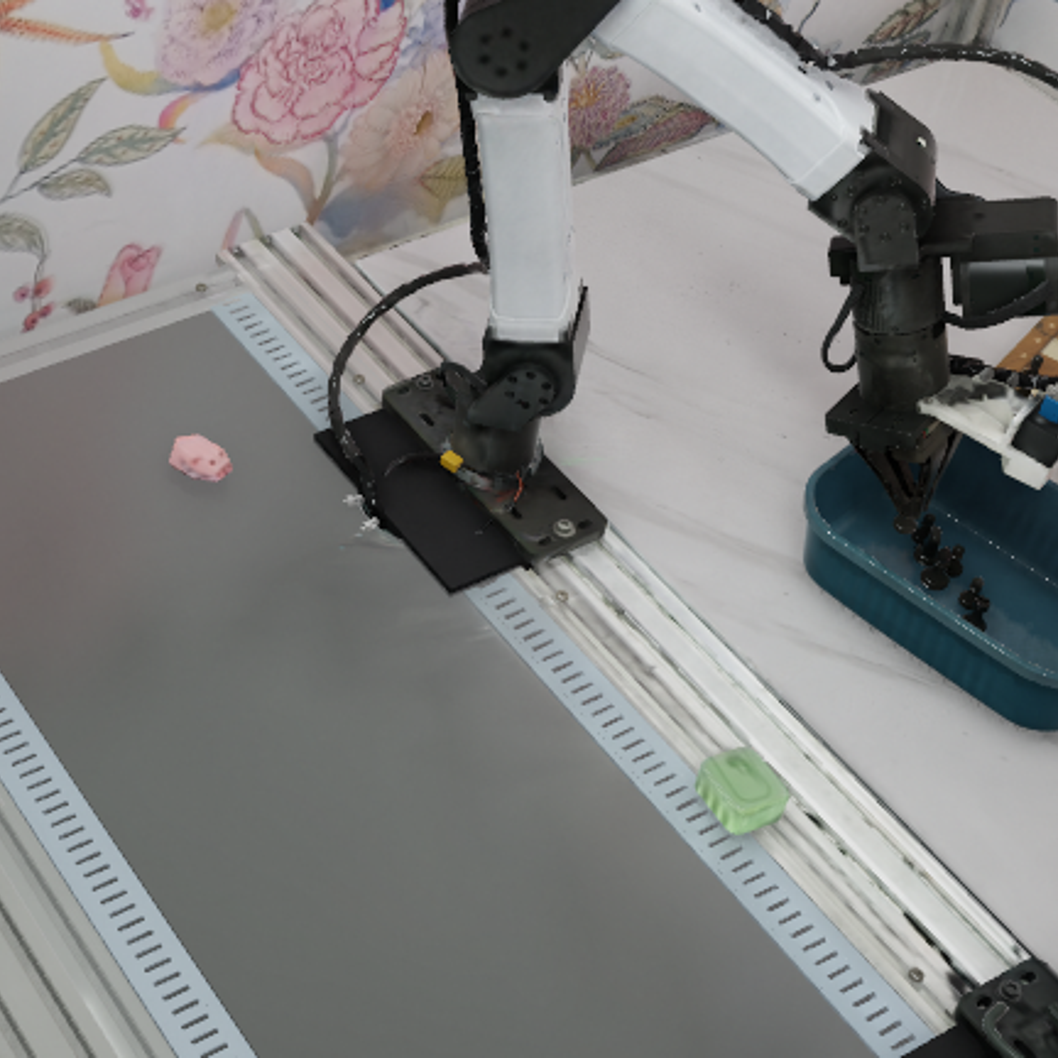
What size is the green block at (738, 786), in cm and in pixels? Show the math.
Actual span ≈ 5.5 cm
Opposite edges: (713, 754), (769, 824)
Span in pixels = √((769 - 713)² + (824 - 754)²) = 90 px
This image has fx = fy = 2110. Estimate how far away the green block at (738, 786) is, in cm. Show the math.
Distance from the camera = focal length · actual span / span in pixels = 2110 · 5.5 / 90 = 128.9 cm
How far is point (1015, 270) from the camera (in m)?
1.293
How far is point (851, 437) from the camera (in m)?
1.375
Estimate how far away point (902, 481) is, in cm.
143.6
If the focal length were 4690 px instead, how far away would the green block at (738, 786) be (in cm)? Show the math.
Distance from the camera = focal length · actual span / span in pixels = 4690 · 5.5 / 90 = 286.6 cm
